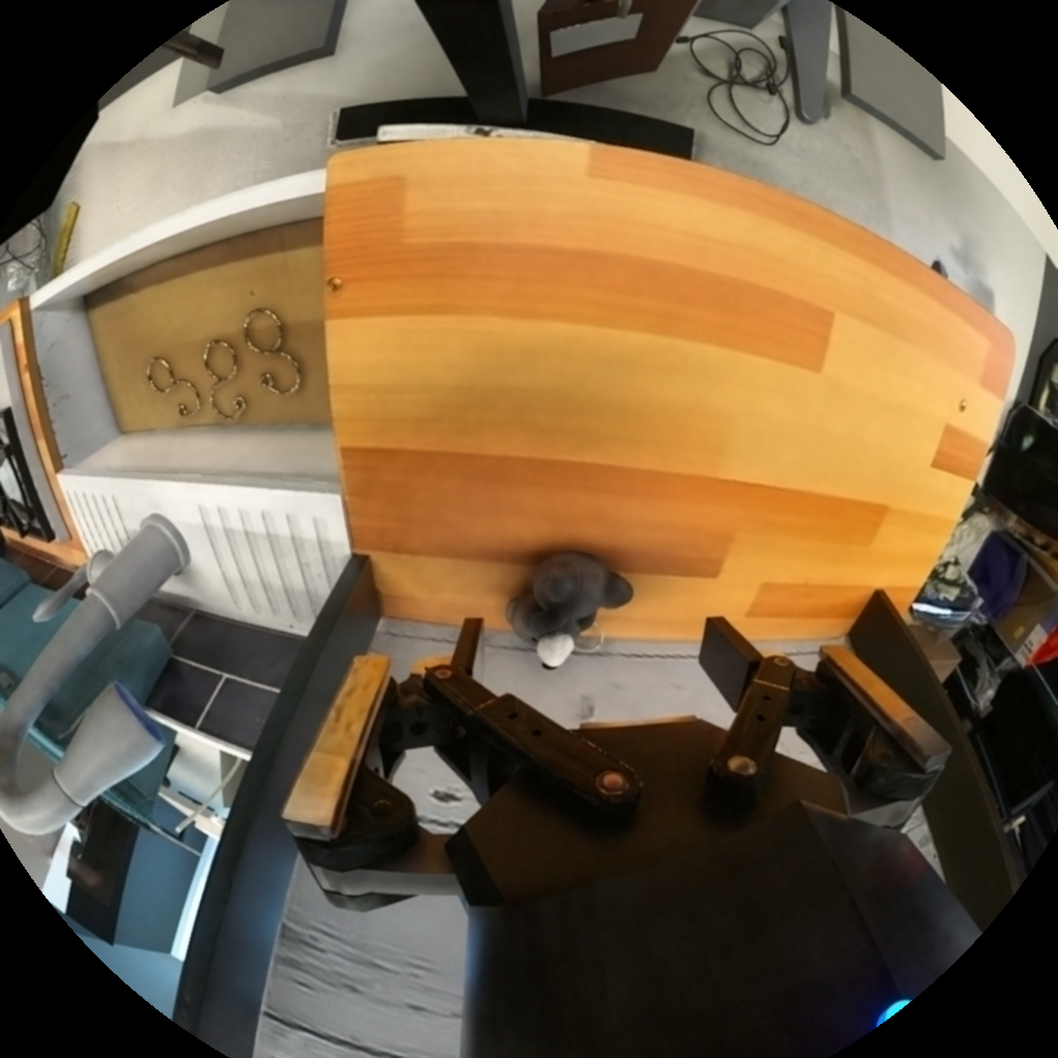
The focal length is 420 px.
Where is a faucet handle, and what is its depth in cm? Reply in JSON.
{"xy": [81, 576], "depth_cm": 17.4}
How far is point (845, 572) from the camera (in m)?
0.212
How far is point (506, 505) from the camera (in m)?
0.197
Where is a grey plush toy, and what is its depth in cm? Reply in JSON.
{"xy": [554, 616], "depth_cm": 19.1}
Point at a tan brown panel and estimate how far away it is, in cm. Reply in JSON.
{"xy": [157, 296], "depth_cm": 20.0}
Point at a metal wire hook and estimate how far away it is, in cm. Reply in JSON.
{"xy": [278, 323], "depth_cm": 22.8}
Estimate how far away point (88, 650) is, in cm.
13.9
